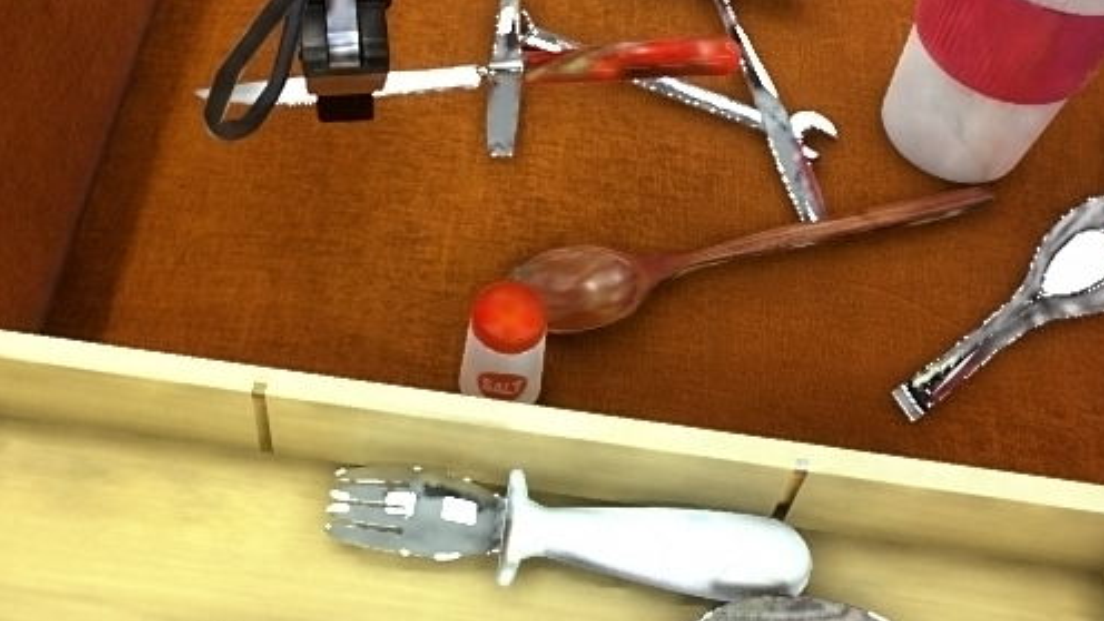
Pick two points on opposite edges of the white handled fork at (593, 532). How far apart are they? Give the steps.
Actual size ≈ 13.2 cm
Edges: (331, 514), (807, 548)
Size in pixels = √((807 - 331)² + (548 - 514)²) = 477 px
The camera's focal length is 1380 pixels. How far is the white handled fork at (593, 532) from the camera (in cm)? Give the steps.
Distance = focal length · actual size / size in pixels = 1380 · 13.2 / 477 = 38.2 cm
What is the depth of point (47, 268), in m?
0.568
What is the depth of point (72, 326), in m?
0.576
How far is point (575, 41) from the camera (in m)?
0.676
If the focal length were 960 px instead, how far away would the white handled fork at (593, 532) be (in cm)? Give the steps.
Distance = focal length · actual size / size in pixels = 960 · 13.2 / 477 = 26.6 cm
